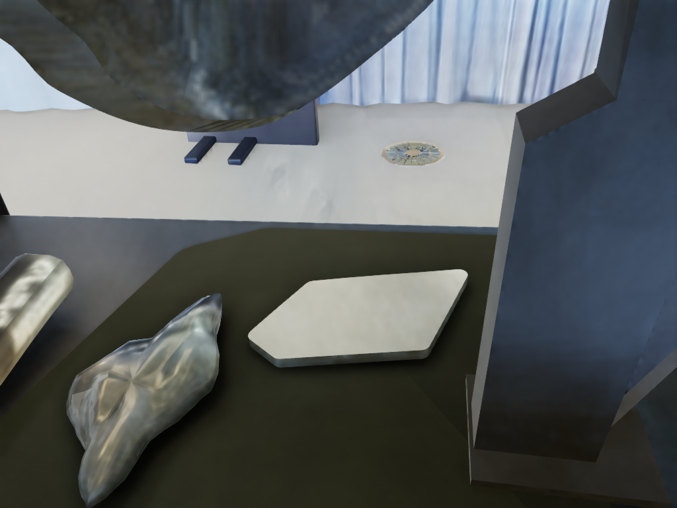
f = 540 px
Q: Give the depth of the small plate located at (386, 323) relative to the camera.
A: 17.9 cm
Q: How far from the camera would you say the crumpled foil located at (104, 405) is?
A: 14.5 cm
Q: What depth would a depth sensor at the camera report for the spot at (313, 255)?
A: 22.2 cm
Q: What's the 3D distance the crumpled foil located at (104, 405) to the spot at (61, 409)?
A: 2.5 cm
